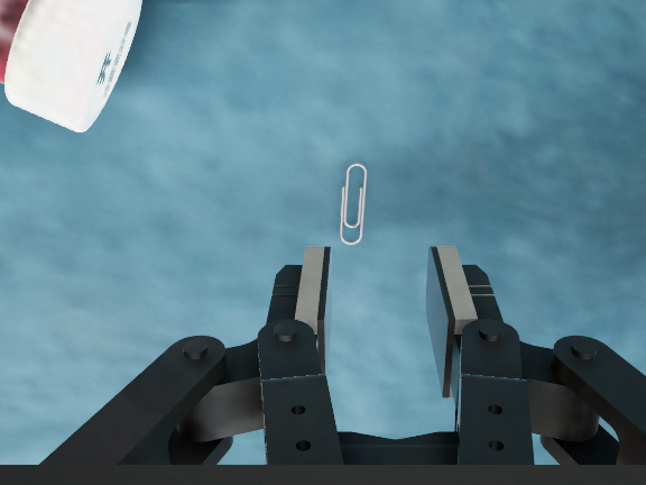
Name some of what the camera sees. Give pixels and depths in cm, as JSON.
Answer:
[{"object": "loose silver paperclip", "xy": [343, 203], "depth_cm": 24.8}]

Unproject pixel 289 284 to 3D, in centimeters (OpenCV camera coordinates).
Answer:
(-0.8, 1.0, 19.2)

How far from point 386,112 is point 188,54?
61 millimetres

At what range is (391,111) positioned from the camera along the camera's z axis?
235 millimetres

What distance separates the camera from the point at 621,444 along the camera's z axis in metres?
0.142

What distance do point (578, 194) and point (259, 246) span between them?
4.12 inches

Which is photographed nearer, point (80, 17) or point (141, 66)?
point (80, 17)

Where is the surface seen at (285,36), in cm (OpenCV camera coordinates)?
(-1.1, -6.0, 22.5)

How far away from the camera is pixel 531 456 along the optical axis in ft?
0.408

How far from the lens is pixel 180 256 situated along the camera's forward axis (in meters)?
0.260

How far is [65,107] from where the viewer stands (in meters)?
0.186

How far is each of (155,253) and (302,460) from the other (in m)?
0.149

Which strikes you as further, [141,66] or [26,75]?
[141,66]

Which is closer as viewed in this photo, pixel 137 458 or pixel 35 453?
pixel 137 458

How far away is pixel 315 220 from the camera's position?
0.828ft

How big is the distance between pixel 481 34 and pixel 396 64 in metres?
0.026

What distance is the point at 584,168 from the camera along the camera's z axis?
24.1 cm

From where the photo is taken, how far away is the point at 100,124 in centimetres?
23.9
